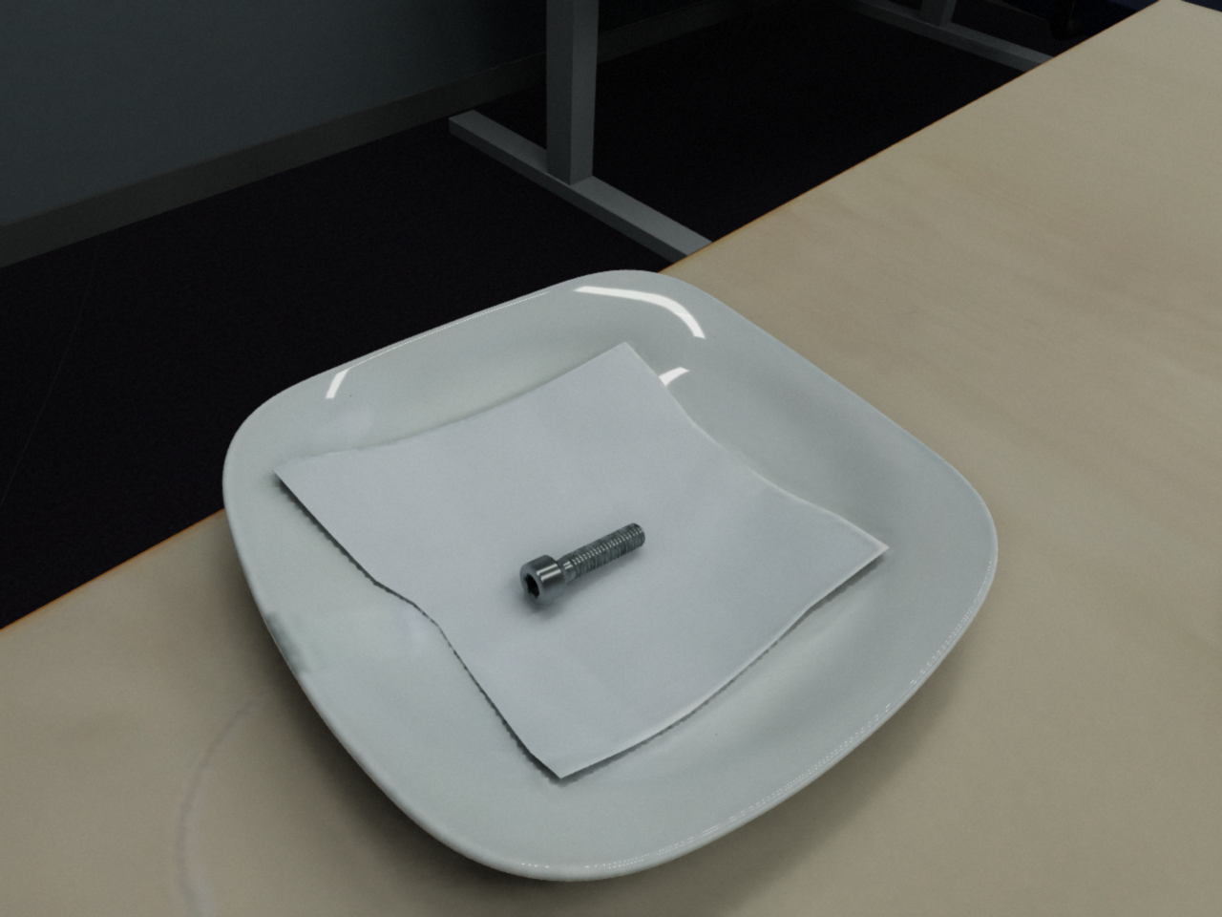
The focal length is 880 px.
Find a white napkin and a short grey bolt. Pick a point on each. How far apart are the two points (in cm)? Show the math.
White napkin: pixel (441, 495), depth ≈ 21.2 cm
Short grey bolt: pixel (542, 580), depth ≈ 18.9 cm
Gap across the image ≈ 3.1 cm
Depth gap = 21.2 − 18.9 = 2.3 cm
Straight-line distance = √(gap across the image² + depth gap²) = √(3.1² + 2.3²) = 3.9 cm
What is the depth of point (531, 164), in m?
1.79
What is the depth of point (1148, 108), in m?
0.43
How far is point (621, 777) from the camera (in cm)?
15.6
